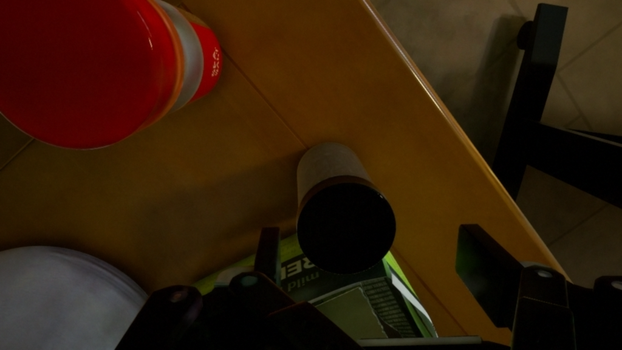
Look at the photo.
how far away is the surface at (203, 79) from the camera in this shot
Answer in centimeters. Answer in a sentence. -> The surface at (203, 79) is at a depth of 19.4 cm.
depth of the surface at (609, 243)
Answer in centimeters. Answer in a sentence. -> Measured from the camera, the surface at (609, 243) is 131.0 cm away.
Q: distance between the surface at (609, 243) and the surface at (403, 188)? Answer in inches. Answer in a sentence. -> The straight-line distance between the surface at (609, 243) and the surface at (403, 188) is 54.6 in.
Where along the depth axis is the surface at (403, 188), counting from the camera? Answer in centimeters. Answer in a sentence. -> The surface at (403, 188) appears at a camera distance of 27.4 cm.
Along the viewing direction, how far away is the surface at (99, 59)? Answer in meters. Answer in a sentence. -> Along the camera's viewing axis, the surface at (99, 59) is 0.117 m out.
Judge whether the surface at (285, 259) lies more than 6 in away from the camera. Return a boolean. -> true
